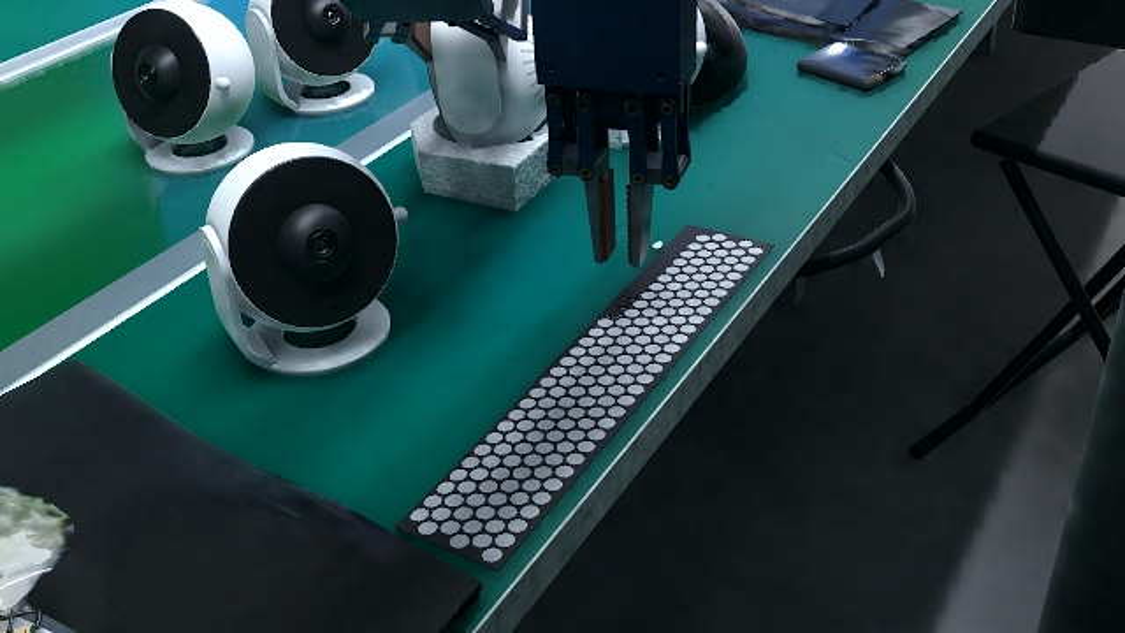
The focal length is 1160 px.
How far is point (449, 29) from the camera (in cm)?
80.0
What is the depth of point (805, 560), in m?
1.530
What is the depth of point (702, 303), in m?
0.729
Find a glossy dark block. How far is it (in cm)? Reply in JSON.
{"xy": [853, 71], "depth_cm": 99.1}
